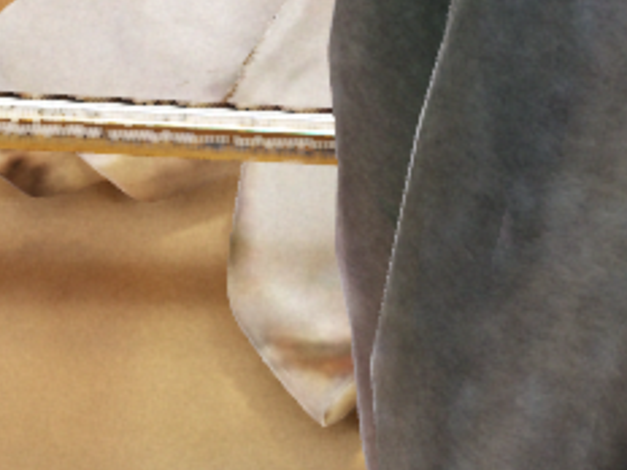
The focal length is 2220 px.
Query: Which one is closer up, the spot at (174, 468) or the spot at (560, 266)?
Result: spot at (560, 266)
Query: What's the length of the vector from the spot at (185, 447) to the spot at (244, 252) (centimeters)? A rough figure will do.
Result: 5
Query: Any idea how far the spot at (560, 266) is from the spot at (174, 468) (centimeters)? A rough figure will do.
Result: 23
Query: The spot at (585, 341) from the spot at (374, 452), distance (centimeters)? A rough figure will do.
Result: 15
